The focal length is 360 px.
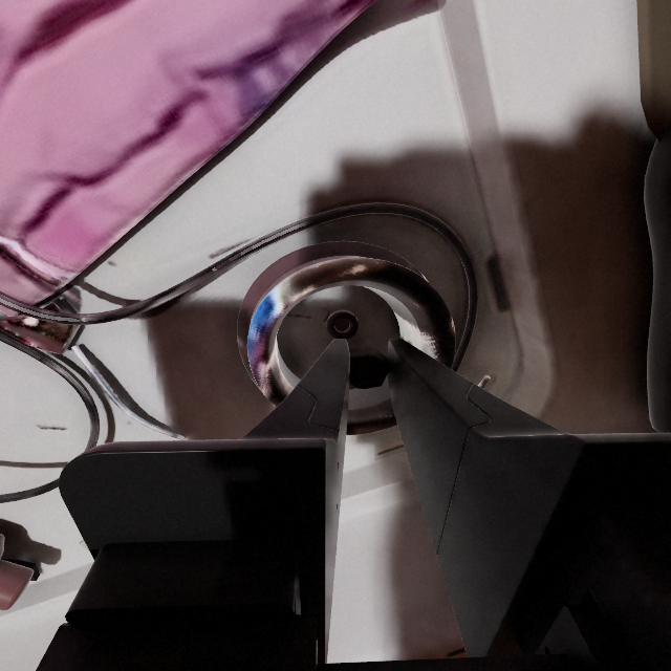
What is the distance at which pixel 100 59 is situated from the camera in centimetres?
8.0

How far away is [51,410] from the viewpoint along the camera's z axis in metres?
0.15

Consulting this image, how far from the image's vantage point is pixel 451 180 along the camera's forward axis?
0.368 feet

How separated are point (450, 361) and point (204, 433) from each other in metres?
0.11

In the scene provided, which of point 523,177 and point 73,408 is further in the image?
point 73,408

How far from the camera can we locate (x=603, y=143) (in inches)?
3.73

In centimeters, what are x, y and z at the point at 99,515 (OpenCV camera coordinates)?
(-2.7, 2.0, 4.1)

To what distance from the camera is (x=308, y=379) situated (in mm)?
81

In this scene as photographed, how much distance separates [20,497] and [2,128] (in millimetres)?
132

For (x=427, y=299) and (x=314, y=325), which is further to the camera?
(x=314, y=325)

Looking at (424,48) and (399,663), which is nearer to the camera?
(399,663)

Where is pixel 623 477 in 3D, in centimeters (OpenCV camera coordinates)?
(3.3, 1.6, 4.1)

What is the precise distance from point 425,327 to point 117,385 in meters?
0.12

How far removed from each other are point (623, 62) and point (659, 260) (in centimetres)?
5.2

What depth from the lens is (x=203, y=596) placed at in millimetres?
38

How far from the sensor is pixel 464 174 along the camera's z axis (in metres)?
0.11

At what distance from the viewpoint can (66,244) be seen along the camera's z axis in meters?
0.11
